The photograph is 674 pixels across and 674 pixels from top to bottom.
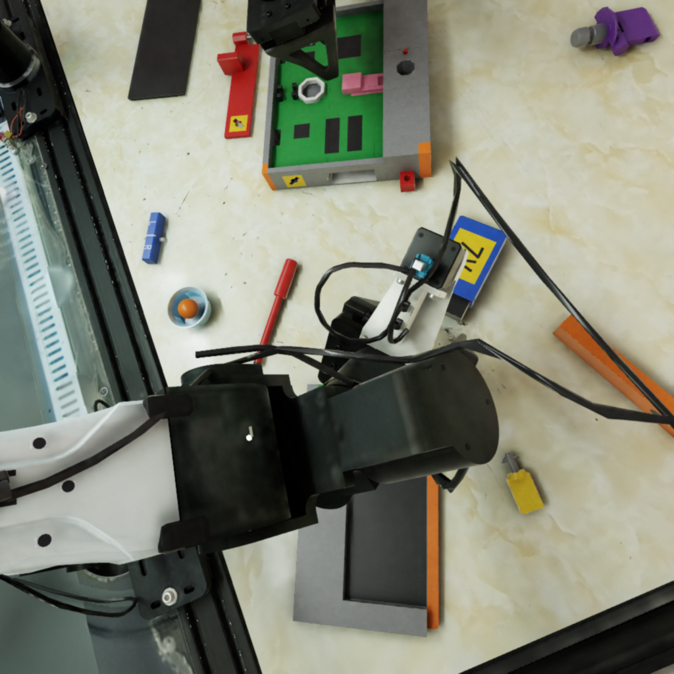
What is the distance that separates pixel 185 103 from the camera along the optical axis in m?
0.60

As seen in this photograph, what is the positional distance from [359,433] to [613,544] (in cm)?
31.4

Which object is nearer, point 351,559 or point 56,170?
point 351,559

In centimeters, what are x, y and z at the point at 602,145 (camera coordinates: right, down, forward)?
(27.1, -19.5, 48.3)

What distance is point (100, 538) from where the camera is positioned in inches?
6.75

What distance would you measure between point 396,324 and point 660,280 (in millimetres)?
302

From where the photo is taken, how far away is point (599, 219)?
46.5 centimetres

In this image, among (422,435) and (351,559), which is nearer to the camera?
(422,435)

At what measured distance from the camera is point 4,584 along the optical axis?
0.49m

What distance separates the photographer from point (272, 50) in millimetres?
429

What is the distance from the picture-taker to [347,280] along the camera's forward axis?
1.648 feet

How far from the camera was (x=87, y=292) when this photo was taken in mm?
561

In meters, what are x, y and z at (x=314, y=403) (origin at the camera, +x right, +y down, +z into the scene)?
(-0.011, 0.033, 0.239)

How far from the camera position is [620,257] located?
453 millimetres

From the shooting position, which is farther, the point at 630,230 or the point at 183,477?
the point at 630,230

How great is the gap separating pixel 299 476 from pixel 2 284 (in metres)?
0.54

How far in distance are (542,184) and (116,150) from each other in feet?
1.69
